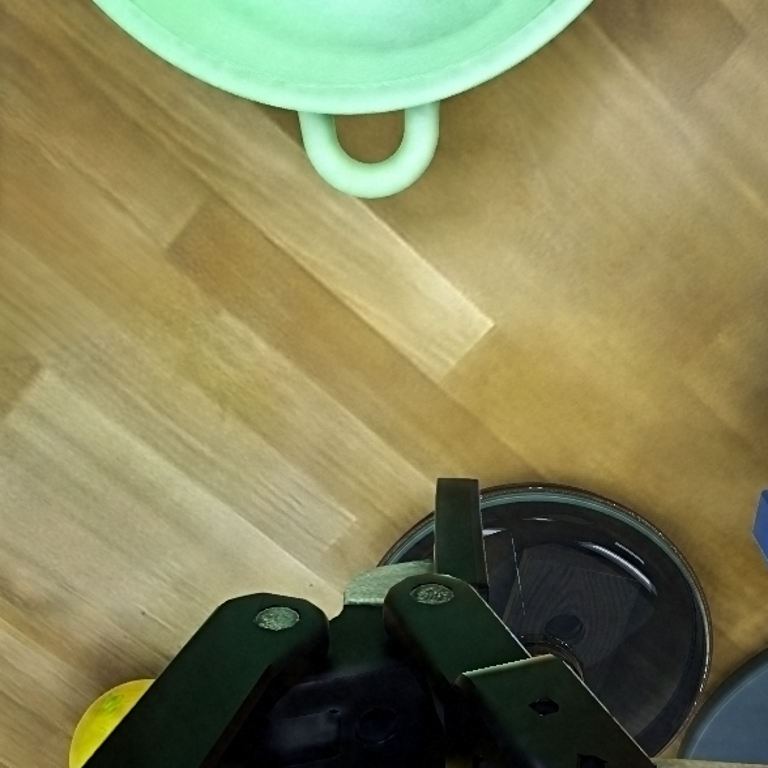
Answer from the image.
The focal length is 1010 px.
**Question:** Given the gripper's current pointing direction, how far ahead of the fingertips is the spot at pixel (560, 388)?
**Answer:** 0.150 meters

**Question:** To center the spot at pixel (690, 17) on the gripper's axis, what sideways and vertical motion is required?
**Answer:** 0.034 meters right; 0.087 meters up

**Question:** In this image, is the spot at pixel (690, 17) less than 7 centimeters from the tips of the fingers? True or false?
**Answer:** false

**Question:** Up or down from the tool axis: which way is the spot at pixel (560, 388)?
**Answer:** down

